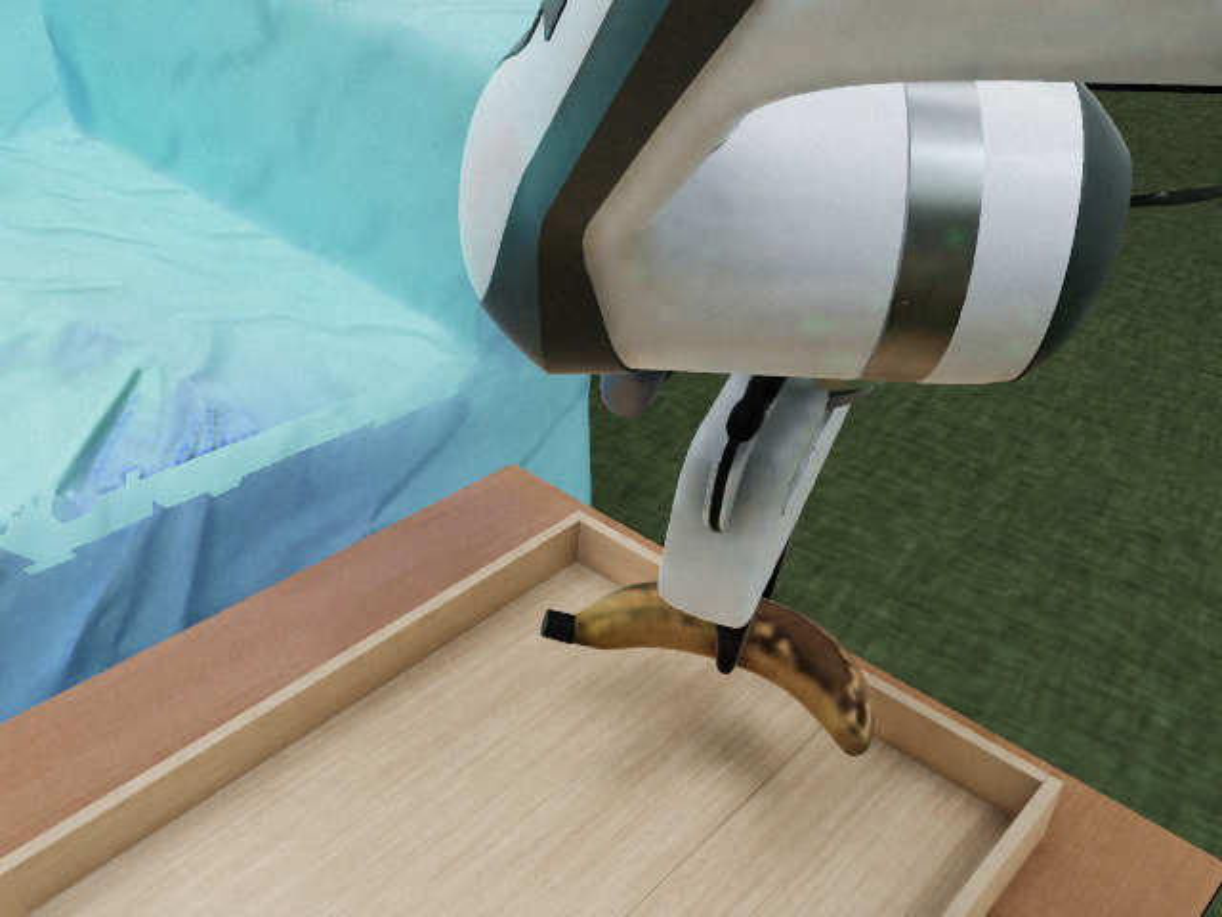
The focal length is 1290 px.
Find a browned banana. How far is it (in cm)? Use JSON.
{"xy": [823, 673], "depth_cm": 57.5}
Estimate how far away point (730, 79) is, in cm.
21.5
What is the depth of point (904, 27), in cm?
18.2
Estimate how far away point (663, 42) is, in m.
0.208
